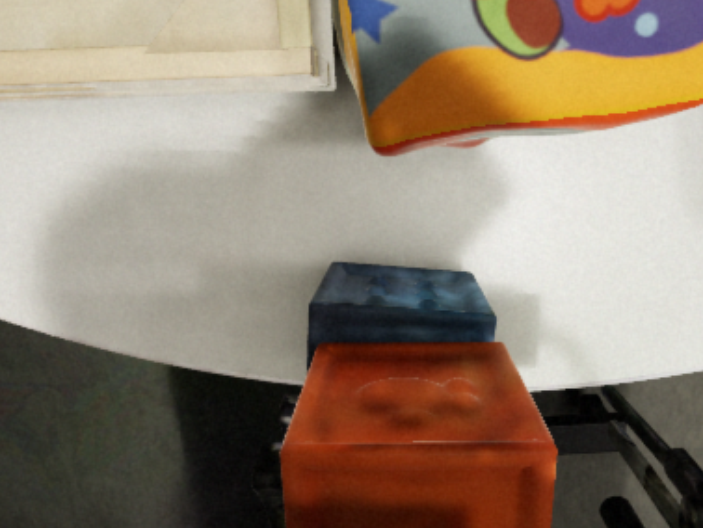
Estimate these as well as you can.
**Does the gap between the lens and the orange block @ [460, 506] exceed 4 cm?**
yes

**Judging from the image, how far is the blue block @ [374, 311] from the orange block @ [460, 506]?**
6.0 cm

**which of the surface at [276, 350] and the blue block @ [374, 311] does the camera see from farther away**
the surface at [276, 350]

